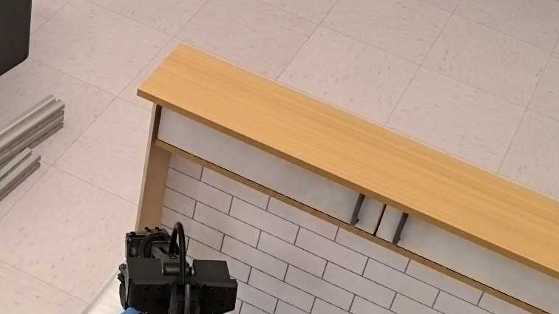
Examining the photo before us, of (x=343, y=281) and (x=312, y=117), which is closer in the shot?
(x=312, y=117)

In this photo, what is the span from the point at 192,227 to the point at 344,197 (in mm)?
311

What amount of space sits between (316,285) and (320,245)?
0.242ft

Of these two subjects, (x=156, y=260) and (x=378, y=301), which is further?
(x=378, y=301)

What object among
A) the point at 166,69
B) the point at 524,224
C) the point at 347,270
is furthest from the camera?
the point at 347,270

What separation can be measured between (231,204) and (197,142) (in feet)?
0.522

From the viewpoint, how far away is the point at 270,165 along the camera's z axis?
1307 millimetres

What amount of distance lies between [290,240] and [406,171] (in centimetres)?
26.4

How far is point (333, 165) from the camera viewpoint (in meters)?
1.235

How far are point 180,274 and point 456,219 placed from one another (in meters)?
0.329

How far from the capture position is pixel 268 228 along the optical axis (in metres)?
1.464

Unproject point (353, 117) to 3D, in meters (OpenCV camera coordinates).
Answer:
(0.086, -0.047, 1.304)

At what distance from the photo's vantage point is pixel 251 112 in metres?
1.275

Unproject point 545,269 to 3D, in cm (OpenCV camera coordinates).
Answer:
(28.1, 11.9, 118.2)

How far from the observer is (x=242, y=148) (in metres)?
1.310

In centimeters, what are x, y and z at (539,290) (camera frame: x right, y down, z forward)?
(29.1, 15.0, 125.3)

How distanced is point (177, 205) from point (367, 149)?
13.83 inches

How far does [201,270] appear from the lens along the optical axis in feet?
3.576

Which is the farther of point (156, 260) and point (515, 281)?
point (515, 281)

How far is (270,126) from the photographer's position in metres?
1.263

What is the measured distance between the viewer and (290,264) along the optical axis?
1.487 meters

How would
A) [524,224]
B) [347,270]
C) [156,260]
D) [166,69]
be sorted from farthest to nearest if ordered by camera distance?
[347,270] > [166,69] > [524,224] > [156,260]

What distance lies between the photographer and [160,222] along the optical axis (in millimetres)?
1545
